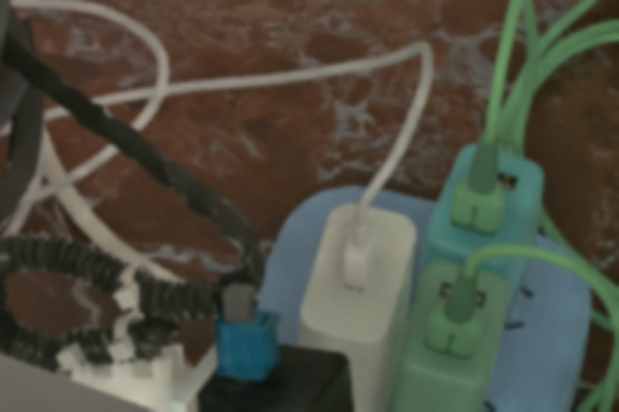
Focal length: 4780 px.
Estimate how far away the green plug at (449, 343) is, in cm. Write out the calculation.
True size ≈ 2.7 cm
Edge pixels: (404, 332), (495, 355)
Apparent size = √((495 − 404)² + (355 − 332)²) = 94 px
Distance from the camera = focal length × true size / apparent size = 4780 × 2.7 / 94 = 137.3 cm
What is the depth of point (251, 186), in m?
1.488
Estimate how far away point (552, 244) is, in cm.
143.7
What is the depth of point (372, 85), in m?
1.511
